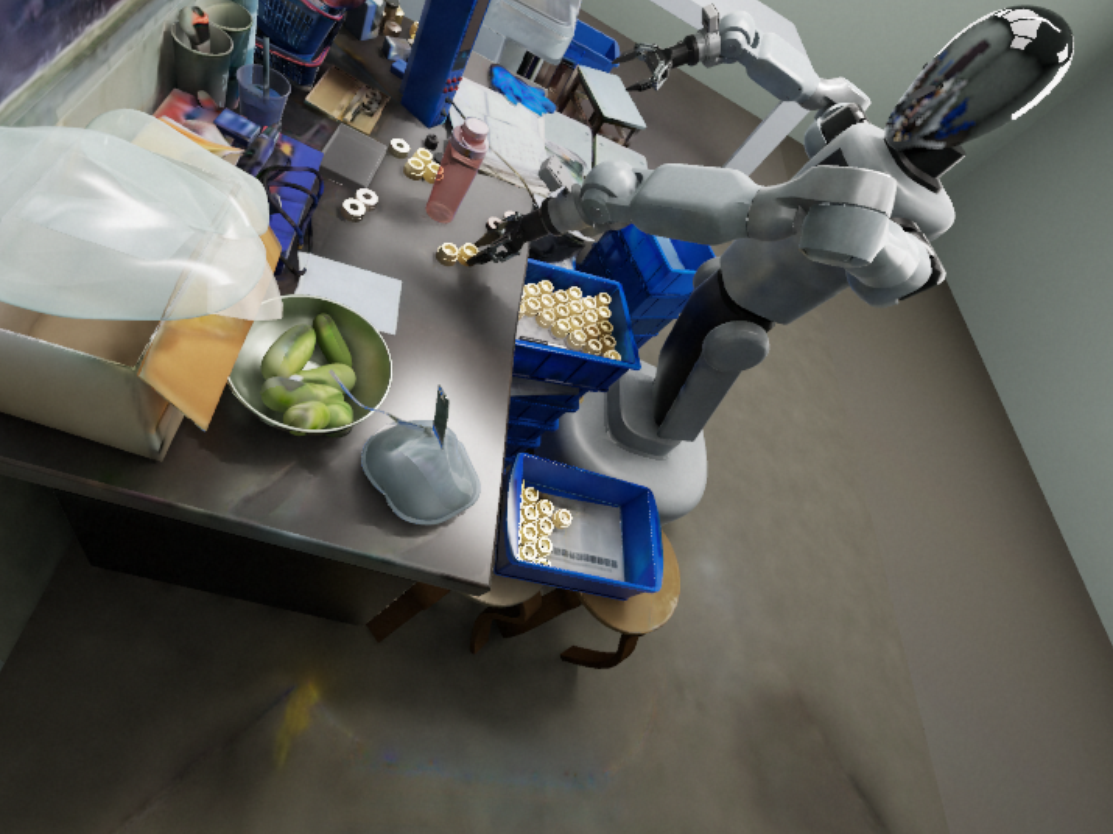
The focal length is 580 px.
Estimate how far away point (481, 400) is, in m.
0.971
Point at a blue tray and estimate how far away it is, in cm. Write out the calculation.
Position in the image: (637, 539)
Edges: (570, 589), (594, 471)
Apparent size = sqrt((594 - 570)^2 + (589 - 471)^2) = 120 px
Physical size ≈ 25.1 cm
Distance from the camera = focal length * physical size / apparent size = 580 * 25.1 / 120 = 121.3 cm
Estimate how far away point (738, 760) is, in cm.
163.6
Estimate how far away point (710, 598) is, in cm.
188.5
